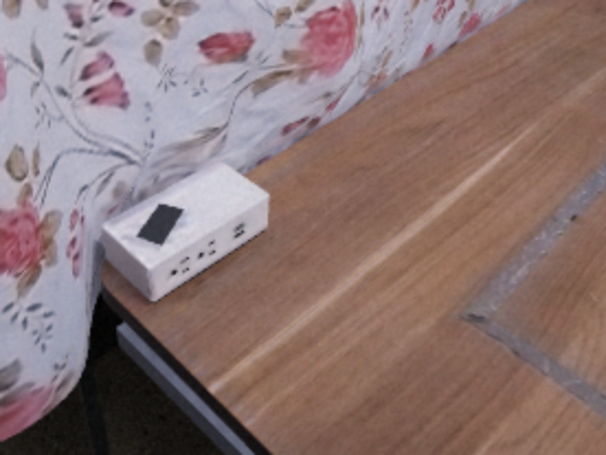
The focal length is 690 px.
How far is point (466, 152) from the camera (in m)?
0.774
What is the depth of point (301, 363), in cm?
55.0
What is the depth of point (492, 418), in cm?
52.1
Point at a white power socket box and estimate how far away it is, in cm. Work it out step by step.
Position in the image: (170, 220)
Edges: (118, 270), (254, 182)
Span in the image = √((254 - 118)² + (270 - 182)²) = 162 px
Physical span ≈ 14.6 cm
Depth = focal length × physical span / span in the image = 690 × 14.6 / 162 = 62.2 cm
